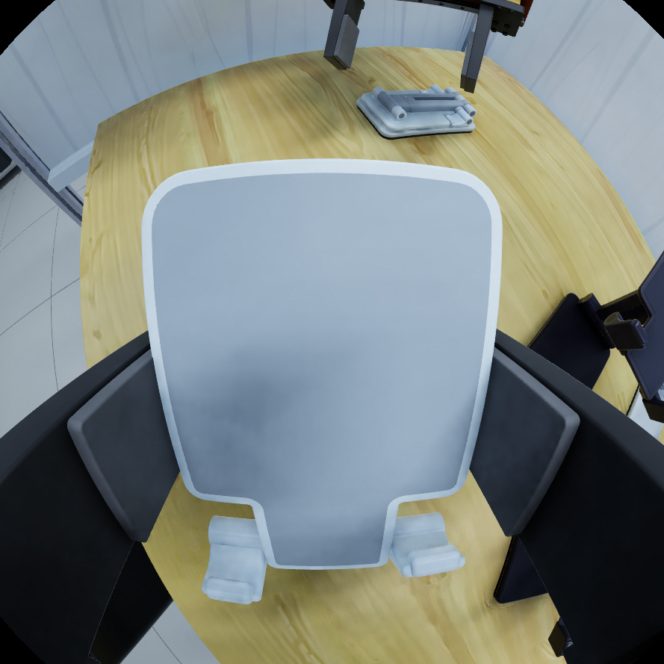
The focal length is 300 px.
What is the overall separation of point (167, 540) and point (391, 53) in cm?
56.3

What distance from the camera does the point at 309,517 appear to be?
59 millimetres

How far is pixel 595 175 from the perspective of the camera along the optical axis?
0.250m

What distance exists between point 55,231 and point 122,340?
160.1 centimetres

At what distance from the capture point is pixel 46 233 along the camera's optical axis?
1020 mm

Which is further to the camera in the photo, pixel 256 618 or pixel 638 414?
pixel 638 414

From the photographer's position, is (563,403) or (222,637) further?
(222,637)

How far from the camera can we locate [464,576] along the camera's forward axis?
0.143 meters

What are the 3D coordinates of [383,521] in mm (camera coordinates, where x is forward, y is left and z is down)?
(60, -12, 44)

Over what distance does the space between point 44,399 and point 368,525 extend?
1440 millimetres

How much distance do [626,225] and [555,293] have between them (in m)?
0.213

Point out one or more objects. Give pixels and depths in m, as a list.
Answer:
- black phone stand (576,334): 0.180 m

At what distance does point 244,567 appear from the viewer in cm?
6.1

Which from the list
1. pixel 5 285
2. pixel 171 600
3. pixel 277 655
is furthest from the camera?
pixel 5 285

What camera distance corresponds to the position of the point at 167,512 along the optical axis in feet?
0.488

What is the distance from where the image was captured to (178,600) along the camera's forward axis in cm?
13.1

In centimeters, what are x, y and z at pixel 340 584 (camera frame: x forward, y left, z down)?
(14.2, -0.4, 15.6)

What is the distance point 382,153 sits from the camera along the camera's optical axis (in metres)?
0.223
